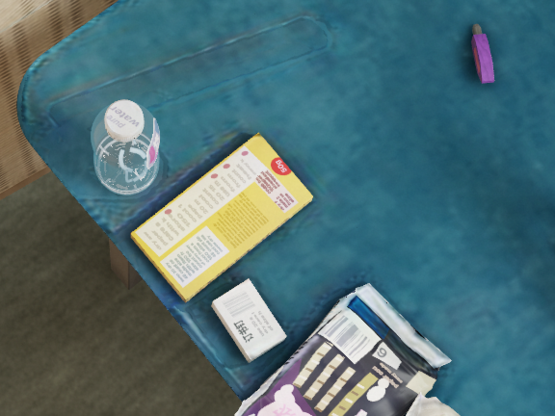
Would the yellow box near 210,222 be more than 0.6 m from the camera in this shot? Return JSON. Answer: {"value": true}
Let me check the distance from the small white box near 254,331 to the yellow box near 210,222. Measure in m. Return JSON. Answer: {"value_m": 0.11}
Looking at this photo, what's the depth of the small white box near 254,331? Measure in m. Return JSON. Answer: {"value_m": 1.48}
Please tell me the depth of the spot at pixel 285,397 as seen from the camera. Measure in m. Return JSON. Answer: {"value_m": 1.47}
the spot at pixel 137,361 further from lens than the spot at pixel 351,262
Return JSON. Answer: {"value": true}
How much distance lies between the spot at pixel 285,397 and the spot at pixel 351,262, point to point? Measure in m. Return JSON. Answer: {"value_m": 0.14}
Which is closer: the spot at pixel 391,329, the spot at pixel 43,289? Return JSON. Answer: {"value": "spot at pixel 391,329"}
